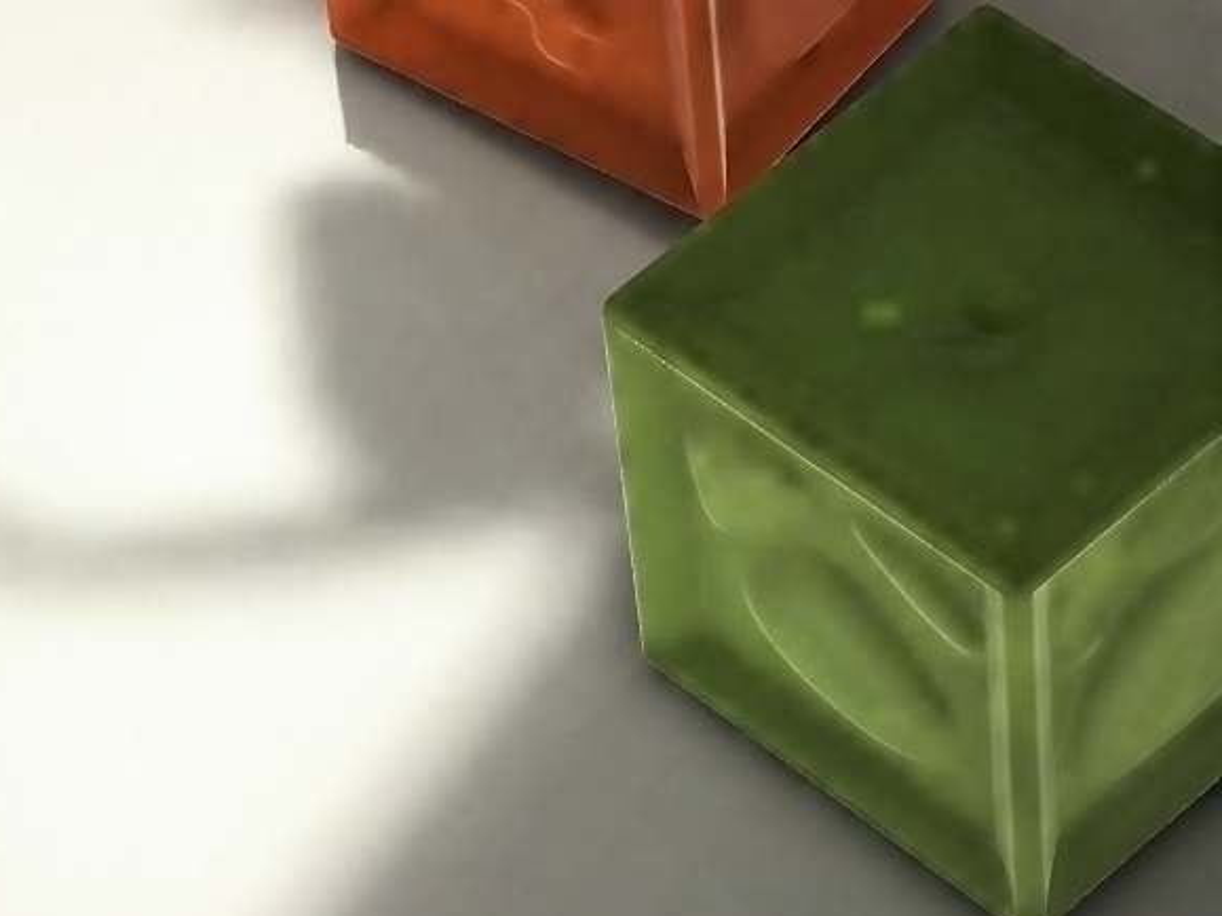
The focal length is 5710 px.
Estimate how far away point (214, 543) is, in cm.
58.9
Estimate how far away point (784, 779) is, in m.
0.561
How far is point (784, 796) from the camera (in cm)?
56.0
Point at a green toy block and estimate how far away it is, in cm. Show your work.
Pixel: (830, 556)
Endpoints: (911, 59), (911, 852)
Size in pixels = 852 - 59 = 793 px
Actual size ≈ 7.6 cm
Distance from the camera = focal length × actual size / size in pixels = 5710 × 7.6 / 793 = 54.7 cm
